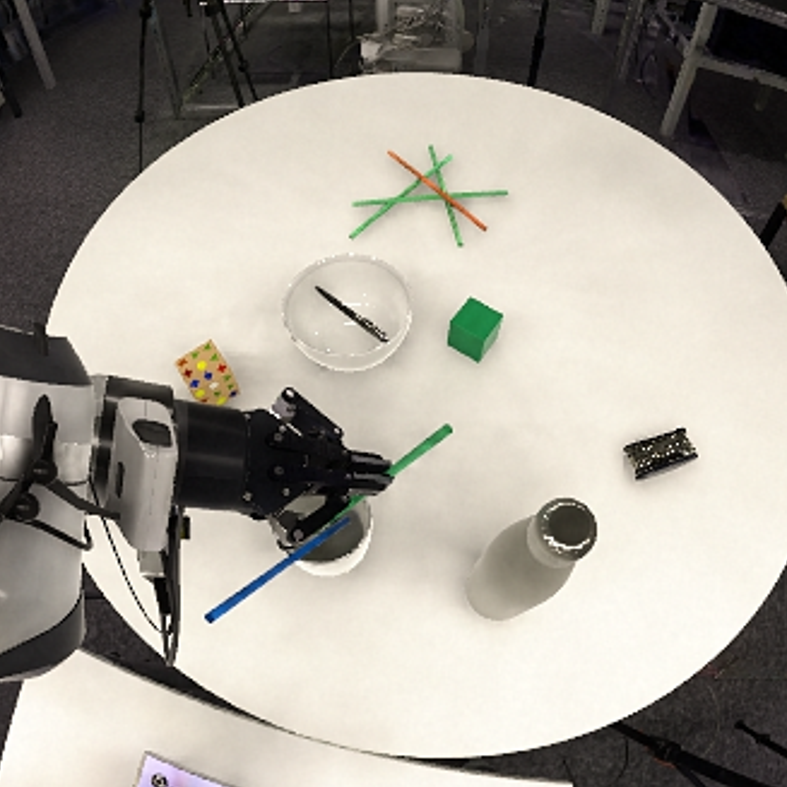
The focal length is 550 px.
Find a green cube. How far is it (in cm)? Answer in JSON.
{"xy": [475, 321], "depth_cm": 66.1}
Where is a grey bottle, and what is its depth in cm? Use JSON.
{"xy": [496, 578], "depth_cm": 39.8}
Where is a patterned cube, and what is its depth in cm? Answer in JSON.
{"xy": [200, 379], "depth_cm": 60.6}
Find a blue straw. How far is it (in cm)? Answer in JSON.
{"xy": [244, 593], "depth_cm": 36.5}
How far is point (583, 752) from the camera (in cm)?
99.1
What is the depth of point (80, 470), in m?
0.234
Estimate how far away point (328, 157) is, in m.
0.914
